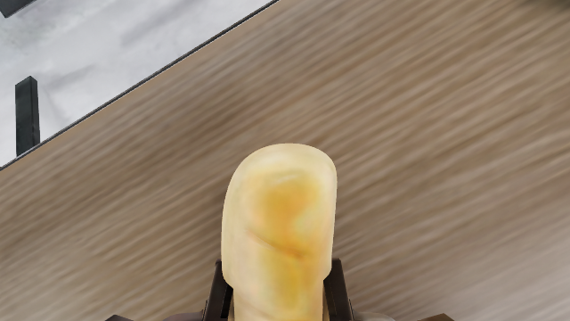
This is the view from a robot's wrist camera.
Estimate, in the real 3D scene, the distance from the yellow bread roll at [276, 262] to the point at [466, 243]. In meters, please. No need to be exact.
0.10
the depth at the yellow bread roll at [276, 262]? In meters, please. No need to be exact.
0.16
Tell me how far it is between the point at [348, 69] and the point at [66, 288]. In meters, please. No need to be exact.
0.14
